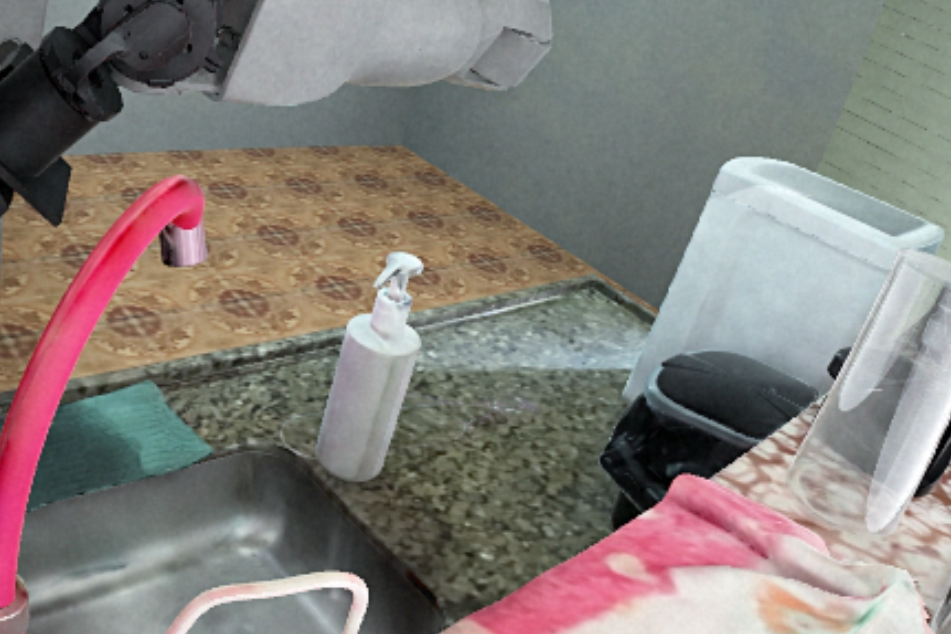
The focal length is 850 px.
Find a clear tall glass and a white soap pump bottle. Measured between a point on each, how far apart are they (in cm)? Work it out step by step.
Clear tall glass: at (930, 310), depth ~ 45.8 cm
White soap pump bottle: at (369, 429), depth ~ 81.7 cm
Offset across the image ~ 39.9 cm
Depth offset = 81.7 - 45.8 = 35.9 cm
Straight-line distance = sqrt(offset across the image**2 + depth offset**2) = sqrt(39.9**2 + 35.9**2) = 53.7 cm
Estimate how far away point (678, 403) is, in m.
0.802
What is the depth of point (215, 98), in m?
0.481
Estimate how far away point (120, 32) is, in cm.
39.9
